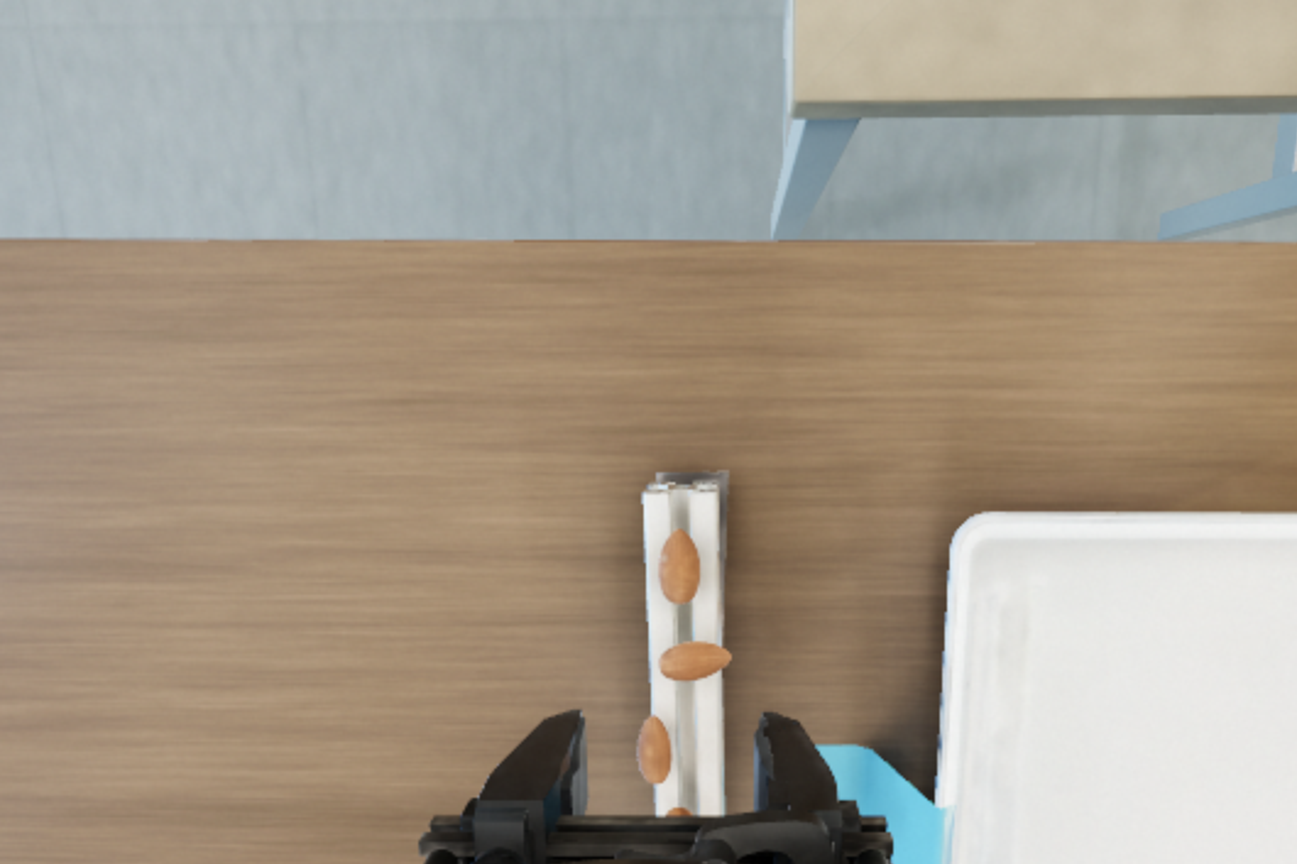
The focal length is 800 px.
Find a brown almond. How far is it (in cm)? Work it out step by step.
Pixel: (679, 551)
Endpoints: (679, 528), (679, 604)
Size in pixels = 604 - 528 = 76 px
True size: about 2.0 cm
Distance = focal length * true size / size in pixels = 800 * 2.0 / 76 = 21.1 cm
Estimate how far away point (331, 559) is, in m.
0.243
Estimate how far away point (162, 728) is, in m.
0.256
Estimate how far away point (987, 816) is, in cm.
25.4
